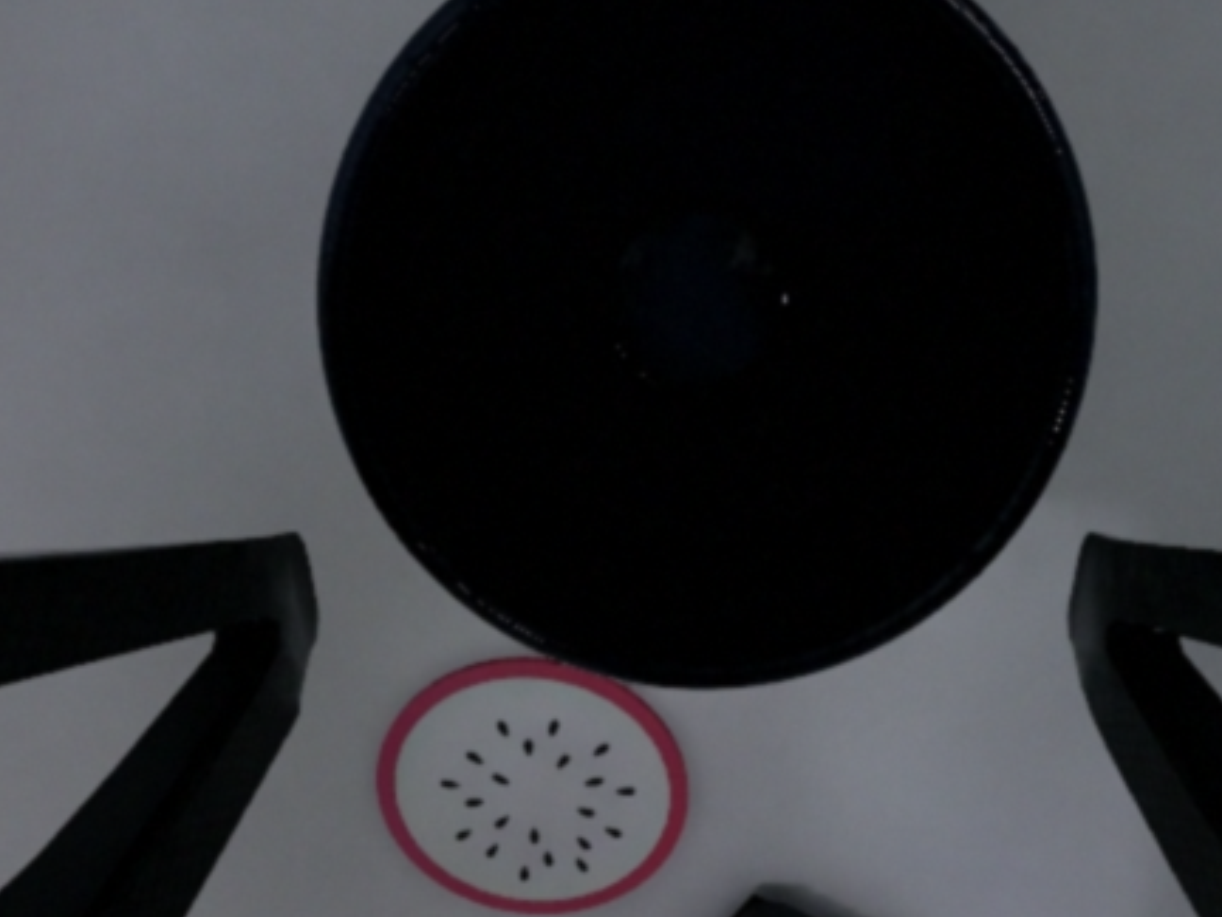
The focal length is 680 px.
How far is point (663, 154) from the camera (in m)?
0.128
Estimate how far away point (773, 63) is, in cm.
9.1
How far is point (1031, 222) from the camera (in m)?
0.077
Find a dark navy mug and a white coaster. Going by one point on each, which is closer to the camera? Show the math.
Dark navy mug: pixel (827, 321), depth: about 14.5 cm
White coaster: pixel (468, 771), depth: about 21.2 cm
Comparison: 14.5 < 21.2
Answer: dark navy mug
